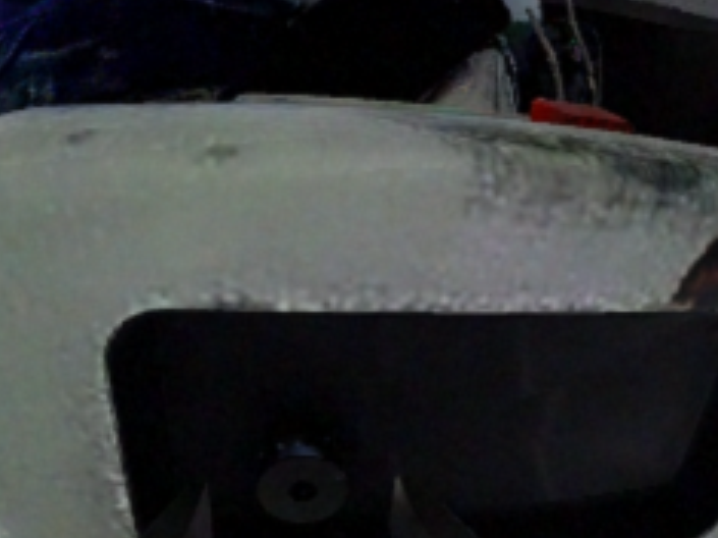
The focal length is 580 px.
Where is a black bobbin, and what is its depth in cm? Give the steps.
Position in the image: (313, 496)
Opposite edges: (260, 476), (345, 476)
Size in the image = 345 - 260 = 85 px
True size ≈ 1.6 cm
Distance = focal length * true size / size in the image = 580 * 1.6 / 85 = 10.9 cm
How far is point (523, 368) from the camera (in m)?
0.112
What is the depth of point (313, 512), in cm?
11.1
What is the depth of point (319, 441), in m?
0.114
